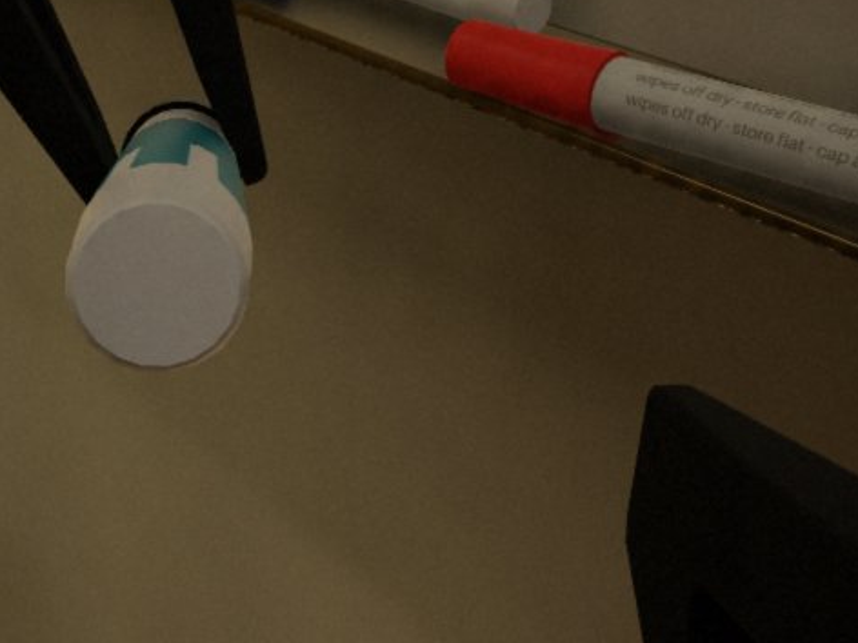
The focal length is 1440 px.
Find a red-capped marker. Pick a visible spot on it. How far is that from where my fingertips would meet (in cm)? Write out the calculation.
Where the fingertips would meet: pixel (272, 471), depth ~ 10.5 cm
Red-capped marker: pixel (655, 93), depth ~ 29.1 cm
Forward = object depth - fingertip depth = 29.1 - 10.5 = 18.6 cm
Right of the fingertips ~ 7.9 cm
Down from the fingertips ~ -5.0 cm
Straight-line distance = sqrt(forward**2 + right**2 + down**2) = sqrt(18.6**2 + 7.9**2 + (-5.0)**2) = 20.8 cm
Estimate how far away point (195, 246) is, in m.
0.110
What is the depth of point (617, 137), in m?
0.308
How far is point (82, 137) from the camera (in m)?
0.180
